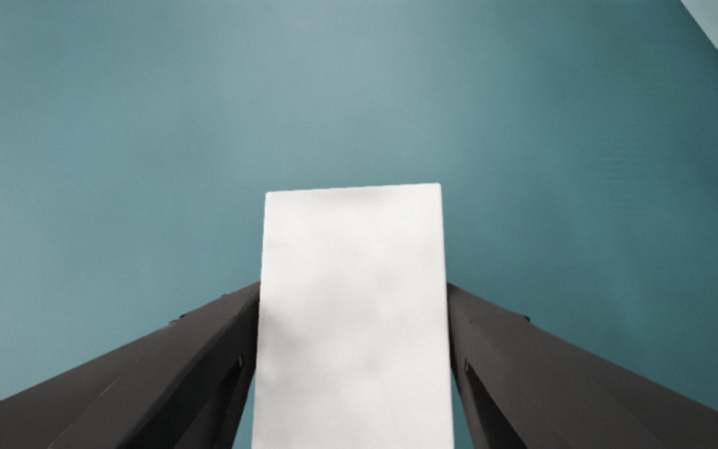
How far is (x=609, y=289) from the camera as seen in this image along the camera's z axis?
217mm

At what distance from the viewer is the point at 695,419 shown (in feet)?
0.221

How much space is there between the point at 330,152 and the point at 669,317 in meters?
0.163

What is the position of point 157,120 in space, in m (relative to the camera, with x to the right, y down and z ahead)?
(-0.098, -0.051, 0.248)

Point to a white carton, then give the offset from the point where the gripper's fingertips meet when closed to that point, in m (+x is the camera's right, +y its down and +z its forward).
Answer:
[323,257], offset (-0.007, -0.009, -0.006)

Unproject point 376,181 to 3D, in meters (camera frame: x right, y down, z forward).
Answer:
(0.008, -0.020, 0.236)

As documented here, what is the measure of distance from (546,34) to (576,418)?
0.249 meters

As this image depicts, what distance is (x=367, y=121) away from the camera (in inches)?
9.79

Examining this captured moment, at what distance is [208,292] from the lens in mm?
215

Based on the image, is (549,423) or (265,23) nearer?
(549,423)

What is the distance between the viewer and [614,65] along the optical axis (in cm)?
26.3

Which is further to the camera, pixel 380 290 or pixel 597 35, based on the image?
pixel 597 35

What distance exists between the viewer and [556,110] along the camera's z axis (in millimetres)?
252

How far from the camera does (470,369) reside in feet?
0.367

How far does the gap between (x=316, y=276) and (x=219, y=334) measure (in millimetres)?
31

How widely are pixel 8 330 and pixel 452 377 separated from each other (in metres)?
0.181

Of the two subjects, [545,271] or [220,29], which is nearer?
[545,271]

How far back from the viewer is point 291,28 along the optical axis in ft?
0.889
